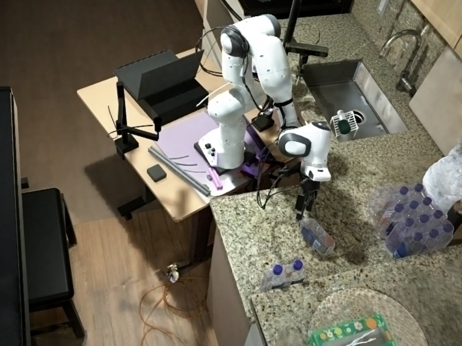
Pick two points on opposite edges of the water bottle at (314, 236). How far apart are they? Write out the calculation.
True size: about 7.1 cm
Endpoints: (309, 241), (323, 228)
Size in pixels = sqrt((323 - 309)^2 + (241 - 228)^2) = 19 px
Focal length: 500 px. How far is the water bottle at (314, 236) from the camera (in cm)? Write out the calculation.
Depth = focal length * true size / size in pixels = 500 * 7.1 / 19 = 186.8 cm
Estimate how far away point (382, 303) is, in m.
1.63
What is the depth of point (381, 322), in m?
1.49
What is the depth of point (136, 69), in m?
2.42
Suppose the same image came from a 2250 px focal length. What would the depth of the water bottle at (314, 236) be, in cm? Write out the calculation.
Depth = focal length * true size / size in pixels = 2250 * 7.1 / 19 = 840.8 cm
